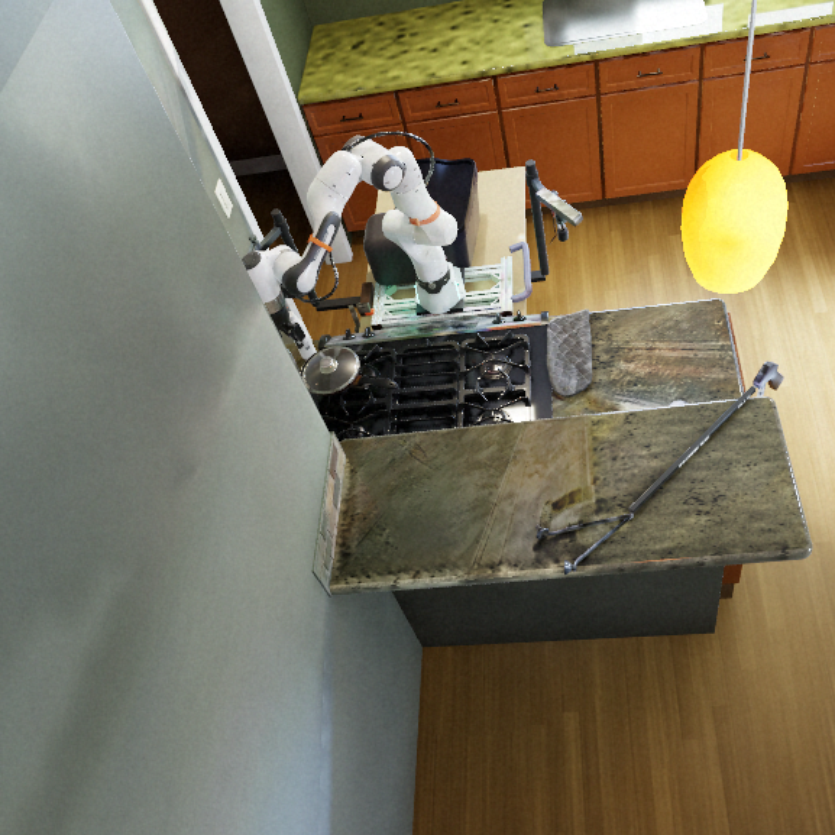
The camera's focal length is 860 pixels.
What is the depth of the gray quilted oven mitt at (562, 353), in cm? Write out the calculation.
Actual size ≈ 14.2 cm
Opposite edges: (547, 353), (591, 353)
Apparent size = 591 - 547 = 44 px
Depth = focal length · actual size / apparent size = 860 · 14.2 / 44 = 277.5 cm
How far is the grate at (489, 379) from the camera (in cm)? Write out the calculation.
Actual size ≈ 22.5 cm
Opposite edges: (459, 379), (529, 379)
Apparent size = 529 - 459 = 70 px
Depth = focal length · actual size / apparent size = 860 · 22.5 / 70 = 276.4 cm
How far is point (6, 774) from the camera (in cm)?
103.1
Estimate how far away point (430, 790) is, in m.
2.980
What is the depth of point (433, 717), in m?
3.126
